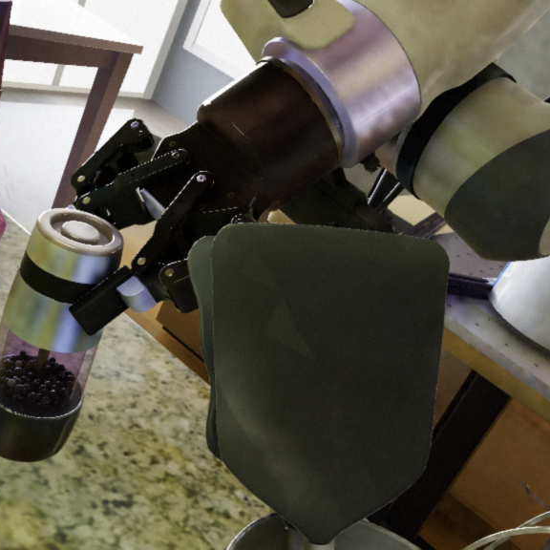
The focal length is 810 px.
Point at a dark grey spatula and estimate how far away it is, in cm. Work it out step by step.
Position in the image: (358, 403)
Endpoints: (303, 542), (333, 227)
Apparent size = √((333 − 303)² + (542 − 227)²) = 316 px
Real size ≈ 11.1 cm
Depth = focal length × real size ÷ apparent size = 810 × 11.1 ÷ 316 = 28.5 cm
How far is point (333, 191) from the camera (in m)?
0.50
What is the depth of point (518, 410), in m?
2.10
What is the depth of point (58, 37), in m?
2.25
